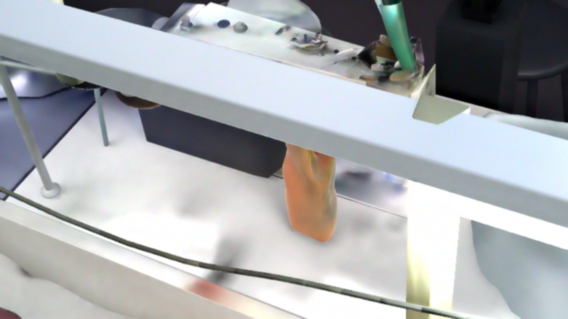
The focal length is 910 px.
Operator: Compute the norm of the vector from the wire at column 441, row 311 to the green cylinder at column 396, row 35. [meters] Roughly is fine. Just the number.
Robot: 0.7
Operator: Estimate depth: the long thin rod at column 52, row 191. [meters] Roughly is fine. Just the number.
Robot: 1.6
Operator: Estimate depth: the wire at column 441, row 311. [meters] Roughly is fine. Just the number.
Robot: 0.7
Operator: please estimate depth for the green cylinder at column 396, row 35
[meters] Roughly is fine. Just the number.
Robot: 1.3
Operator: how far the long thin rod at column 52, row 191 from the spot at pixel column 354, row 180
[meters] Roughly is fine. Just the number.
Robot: 0.5
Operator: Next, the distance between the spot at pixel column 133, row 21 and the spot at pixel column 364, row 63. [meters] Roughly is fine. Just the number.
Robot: 0.6
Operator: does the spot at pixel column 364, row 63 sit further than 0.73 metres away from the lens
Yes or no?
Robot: yes
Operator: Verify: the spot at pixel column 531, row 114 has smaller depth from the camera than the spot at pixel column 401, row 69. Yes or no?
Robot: no
